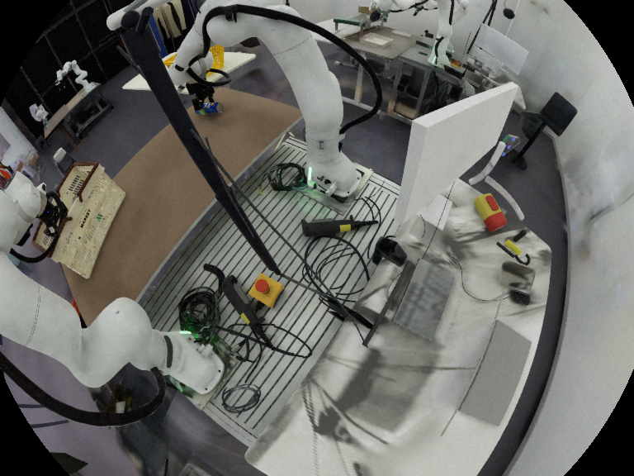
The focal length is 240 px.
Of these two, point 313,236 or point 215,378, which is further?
point 313,236

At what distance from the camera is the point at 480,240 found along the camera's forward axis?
2.274 ft

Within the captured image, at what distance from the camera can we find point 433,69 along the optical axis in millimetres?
1447

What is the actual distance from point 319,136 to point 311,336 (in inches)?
23.75

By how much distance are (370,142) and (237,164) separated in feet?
5.312

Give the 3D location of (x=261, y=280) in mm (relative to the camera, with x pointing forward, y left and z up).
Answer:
(635, 154, -118)

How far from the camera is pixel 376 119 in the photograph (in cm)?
220.8

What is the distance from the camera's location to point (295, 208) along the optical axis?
851 mm

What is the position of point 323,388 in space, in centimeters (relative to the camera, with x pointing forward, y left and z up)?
(52.1, -1.6, -38.6)

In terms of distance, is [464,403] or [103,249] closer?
[464,403]

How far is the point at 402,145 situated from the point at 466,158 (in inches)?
72.79

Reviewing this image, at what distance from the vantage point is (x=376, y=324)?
0.567 meters

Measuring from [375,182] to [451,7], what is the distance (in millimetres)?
1636

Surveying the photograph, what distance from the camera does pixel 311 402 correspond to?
1.654 ft

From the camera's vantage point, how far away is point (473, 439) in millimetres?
415

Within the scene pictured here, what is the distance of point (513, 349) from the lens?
517mm

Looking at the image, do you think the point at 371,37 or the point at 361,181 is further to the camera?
the point at 371,37

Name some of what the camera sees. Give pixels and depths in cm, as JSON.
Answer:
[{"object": "cream basket", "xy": [82, 211], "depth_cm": 53.0}, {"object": "enabling switch", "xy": [254, 323], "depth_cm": 62.6}]
